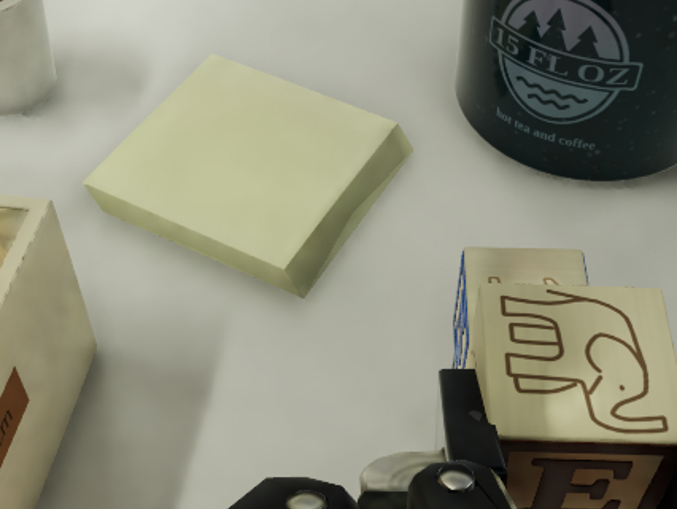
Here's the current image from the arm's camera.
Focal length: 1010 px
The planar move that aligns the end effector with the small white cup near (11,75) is 156mm to the left and 37mm up.
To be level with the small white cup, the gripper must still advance 199mm.
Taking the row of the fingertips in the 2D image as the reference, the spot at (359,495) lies below it.
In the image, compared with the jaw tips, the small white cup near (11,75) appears higher.
